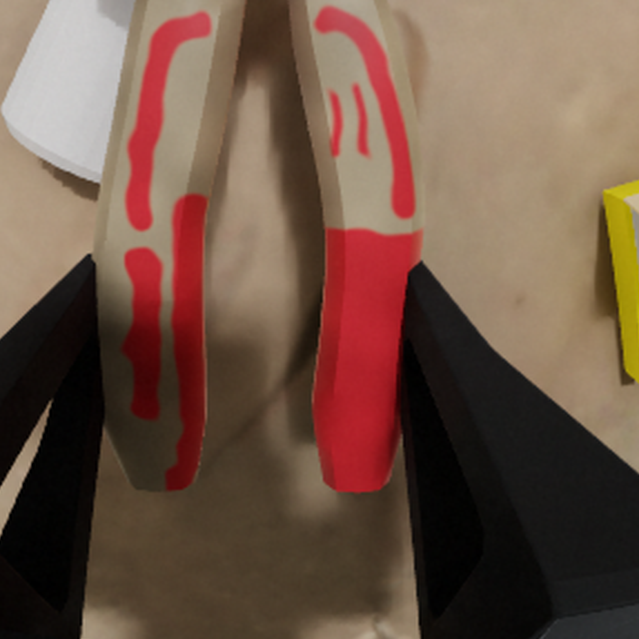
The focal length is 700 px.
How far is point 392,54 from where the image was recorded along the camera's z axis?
0.344 feet

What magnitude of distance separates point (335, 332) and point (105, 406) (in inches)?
1.73

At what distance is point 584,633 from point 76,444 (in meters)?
0.08

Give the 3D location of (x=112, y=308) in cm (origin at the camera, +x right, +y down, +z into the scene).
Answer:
(-3.5, -0.1, 11.6)

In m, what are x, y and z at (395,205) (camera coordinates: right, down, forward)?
(0.012, -0.018, 0.112)

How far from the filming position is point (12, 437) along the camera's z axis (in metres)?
0.08

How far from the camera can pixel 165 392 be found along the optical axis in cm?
12.2

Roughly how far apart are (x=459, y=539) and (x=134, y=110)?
0.09 metres

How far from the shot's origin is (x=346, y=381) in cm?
12.2

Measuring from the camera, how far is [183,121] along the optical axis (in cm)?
10.6

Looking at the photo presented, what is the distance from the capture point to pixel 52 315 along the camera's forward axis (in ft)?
0.33

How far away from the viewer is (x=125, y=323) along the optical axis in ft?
0.38

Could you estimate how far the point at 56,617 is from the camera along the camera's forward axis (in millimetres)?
100

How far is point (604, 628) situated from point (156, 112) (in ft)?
0.31

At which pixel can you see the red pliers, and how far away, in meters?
[343, 56], 0.103 meters
